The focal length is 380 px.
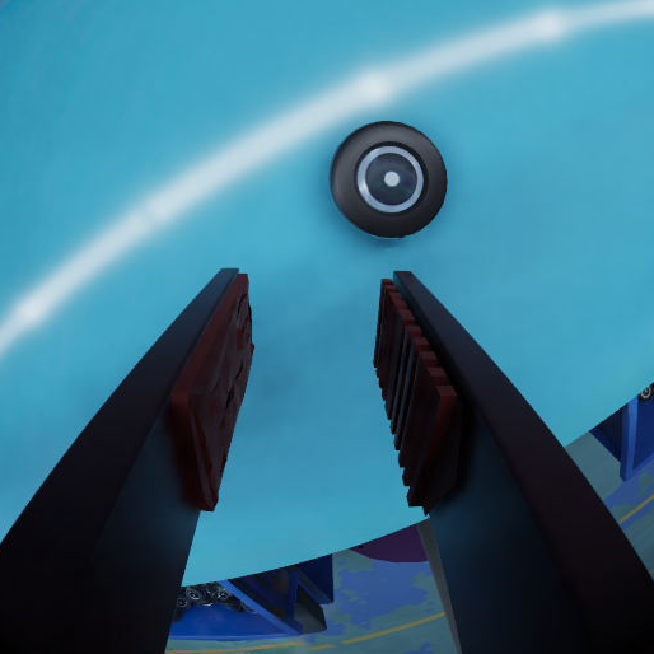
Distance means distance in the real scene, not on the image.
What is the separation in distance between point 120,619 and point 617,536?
40 millimetres

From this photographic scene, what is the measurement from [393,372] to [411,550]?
928 millimetres

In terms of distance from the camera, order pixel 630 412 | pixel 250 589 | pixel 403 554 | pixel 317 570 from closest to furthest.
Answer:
pixel 630 412 → pixel 250 589 → pixel 317 570 → pixel 403 554

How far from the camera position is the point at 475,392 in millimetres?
39

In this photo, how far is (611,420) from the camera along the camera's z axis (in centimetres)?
43.9

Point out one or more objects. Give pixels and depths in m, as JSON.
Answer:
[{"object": "silver wheel hub", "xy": [381, 186], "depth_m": 0.103}, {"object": "black rubber tyre", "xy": [433, 160], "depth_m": 0.100}]

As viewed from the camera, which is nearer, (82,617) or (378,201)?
(82,617)

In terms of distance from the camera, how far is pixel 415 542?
78.6 centimetres

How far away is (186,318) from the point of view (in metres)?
0.05

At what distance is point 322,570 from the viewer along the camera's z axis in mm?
698

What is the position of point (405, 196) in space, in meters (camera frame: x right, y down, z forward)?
(0.023, -0.038, 0.104)

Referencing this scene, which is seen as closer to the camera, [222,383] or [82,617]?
[82,617]

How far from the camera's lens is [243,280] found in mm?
71

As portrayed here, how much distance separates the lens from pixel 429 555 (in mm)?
556

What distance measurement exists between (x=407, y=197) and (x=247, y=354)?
65 millimetres

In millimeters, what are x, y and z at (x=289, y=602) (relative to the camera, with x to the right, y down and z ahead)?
(-51, 443, 494)

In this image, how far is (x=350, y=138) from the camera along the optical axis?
0.10 m

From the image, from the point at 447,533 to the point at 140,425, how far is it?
0.123 feet
